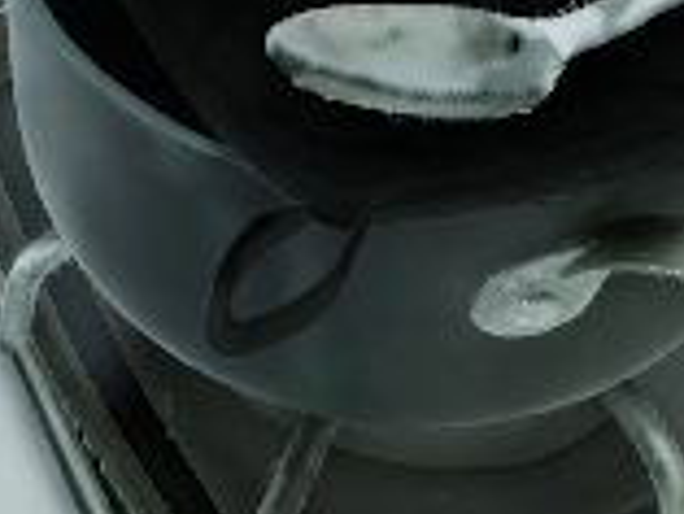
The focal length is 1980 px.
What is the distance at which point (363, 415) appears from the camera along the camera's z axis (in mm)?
377

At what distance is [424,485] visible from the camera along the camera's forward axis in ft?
1.49

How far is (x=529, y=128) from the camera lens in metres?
0.33

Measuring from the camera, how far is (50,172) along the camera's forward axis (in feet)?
1.24

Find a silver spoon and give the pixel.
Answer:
(324, 58)

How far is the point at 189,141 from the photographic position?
329mm

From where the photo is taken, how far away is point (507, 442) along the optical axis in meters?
0.46

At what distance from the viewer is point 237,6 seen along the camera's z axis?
1.157 feet
